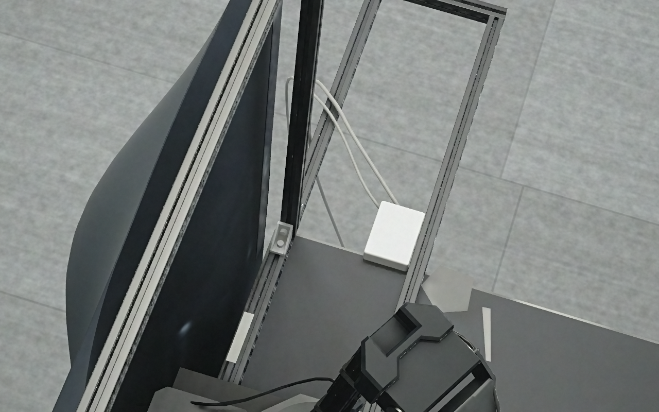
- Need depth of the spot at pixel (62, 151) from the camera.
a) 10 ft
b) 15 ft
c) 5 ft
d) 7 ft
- a
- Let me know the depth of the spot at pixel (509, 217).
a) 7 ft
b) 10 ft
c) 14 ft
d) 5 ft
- b
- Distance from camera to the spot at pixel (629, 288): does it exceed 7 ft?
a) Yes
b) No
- a
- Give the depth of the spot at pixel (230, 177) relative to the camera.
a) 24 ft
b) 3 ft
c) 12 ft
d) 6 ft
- d
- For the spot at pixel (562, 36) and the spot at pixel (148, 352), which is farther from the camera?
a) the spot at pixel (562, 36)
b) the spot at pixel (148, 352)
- a
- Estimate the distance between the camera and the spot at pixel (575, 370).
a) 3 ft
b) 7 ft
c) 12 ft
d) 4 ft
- b
